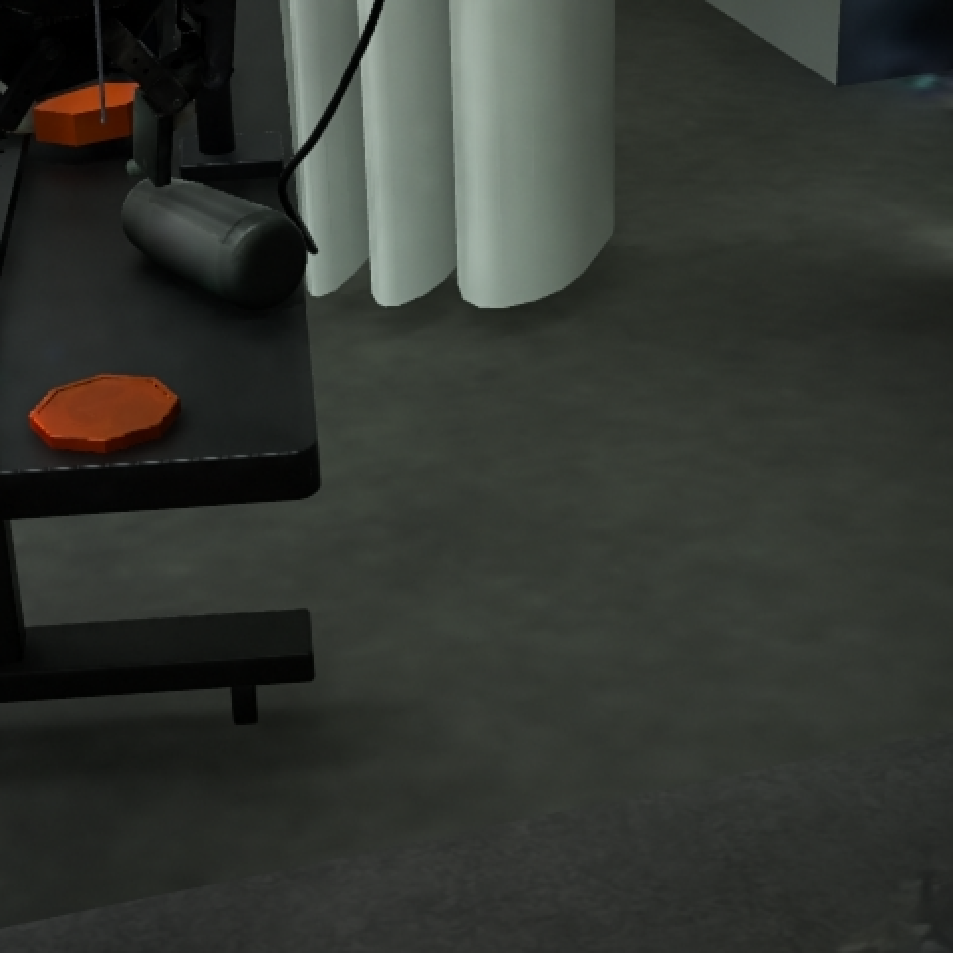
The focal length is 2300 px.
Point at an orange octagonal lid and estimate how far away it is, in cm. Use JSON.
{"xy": [112, 413], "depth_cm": 104.5}
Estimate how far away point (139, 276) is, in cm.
120.5
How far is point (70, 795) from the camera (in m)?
2.194
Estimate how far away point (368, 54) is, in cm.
287.6
